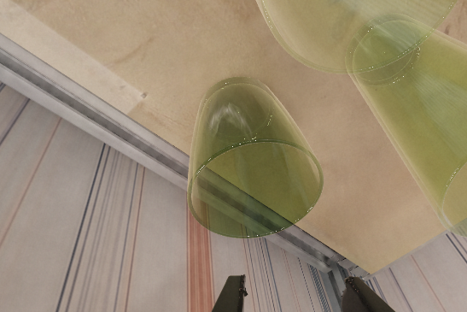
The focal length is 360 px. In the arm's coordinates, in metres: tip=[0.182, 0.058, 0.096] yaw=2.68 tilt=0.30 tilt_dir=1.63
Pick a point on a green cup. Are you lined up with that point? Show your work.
Green cup: at (252, 129)
Where the gripper would land: (231, 54)
Gap right in the image ≈ 0.002 m
Gap up in the image ≈ -0.008 m
Image right, in the arm's axes = (cos(yaw), sin(yaw)) = (cos(2.68), sin(2.68)) = (-0.895, 0.445)
Image up, in the arm's axes = (-sin(yaw), cos(yaw)) = (-0.445, -0.895)
Move = gap right × image right + gap up × image up = 0.002 × (-0.895, 0.445) + (-0.008) × (-0.445, -0.895) = (0.002, 0.008) m
Goal = tip + move = (0.182, 0.058) + (0.002, 0.008) = (0.184, 0.066) m
Length of the move = √(0.002² + 0.008²) = 0.008 m
Lined up (within 0.02 m)? 0.008 < 0.02, so yes
